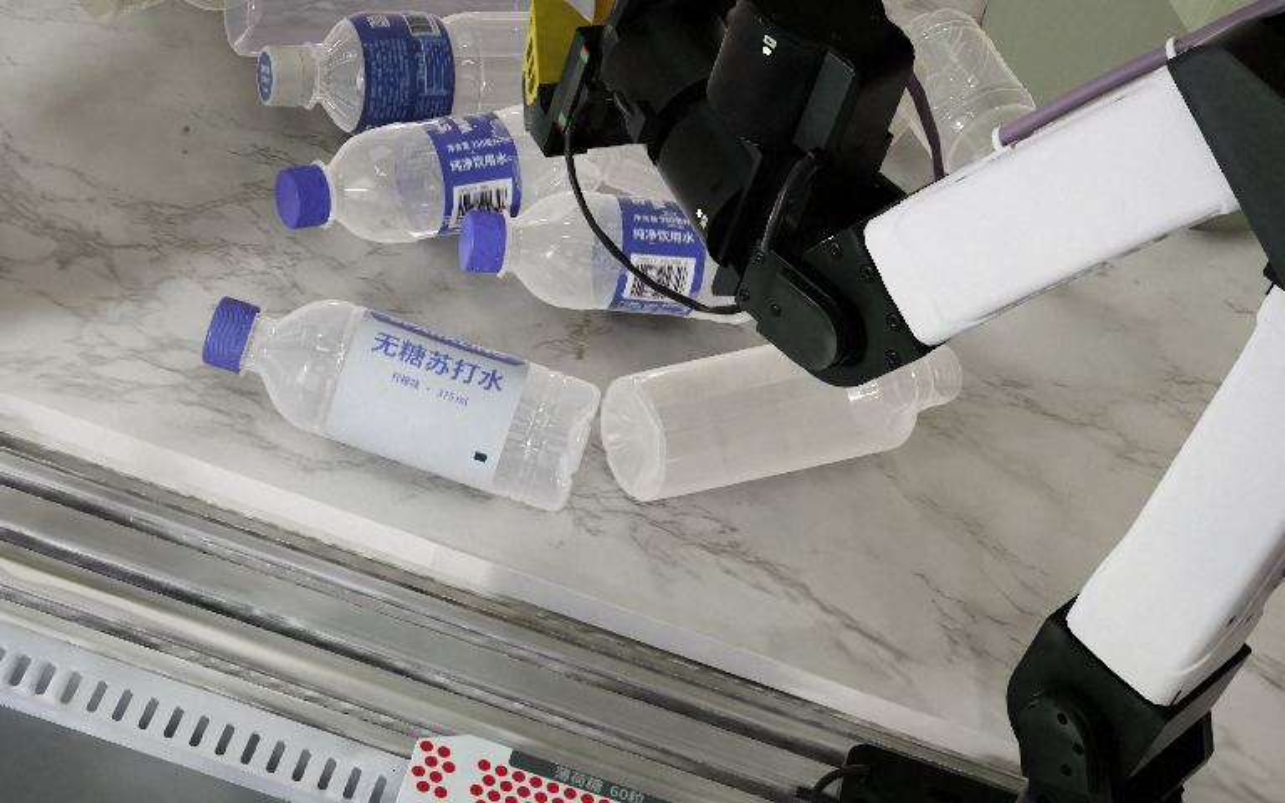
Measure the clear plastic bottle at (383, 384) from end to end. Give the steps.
Physical size ≈ 16.1 cm
Edge pixels: (239, 337), (583, 451)
Size in pixels = √((583 − 239)² + (451 − 337)²) = 362 px
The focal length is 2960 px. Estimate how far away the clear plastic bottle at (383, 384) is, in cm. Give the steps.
Distance = focal length × physical size / size in pixels = 2960 × 16.1 / 362 = 131.6 cm
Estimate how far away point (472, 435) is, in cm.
130.2
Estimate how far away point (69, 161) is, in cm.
142.6
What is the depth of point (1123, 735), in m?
1.160
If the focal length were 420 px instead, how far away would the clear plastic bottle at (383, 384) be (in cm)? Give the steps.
Distance = focal length × physical size / size in pixels = 420 × 16.1 / 362 = 18.7 cm
